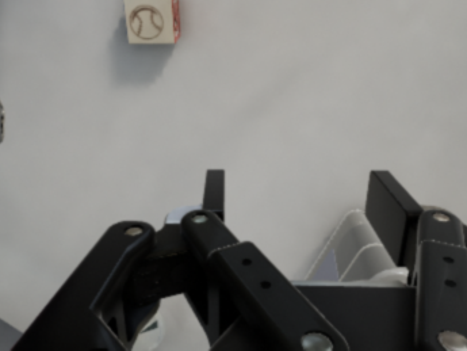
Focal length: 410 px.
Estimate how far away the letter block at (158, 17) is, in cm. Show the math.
True size ≈ 3.6 cm
Opposite edges: (124, 19), (179, 16)
Apparent size = √((179 - 124)² + (19 - 16)²) = 55 px
Distance = focal length · true size / apparent size = 410 · 3.6 / 55 = 26.8 cm
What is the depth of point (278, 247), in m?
0.377
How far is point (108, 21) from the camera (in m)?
0.289
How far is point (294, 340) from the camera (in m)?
0.074
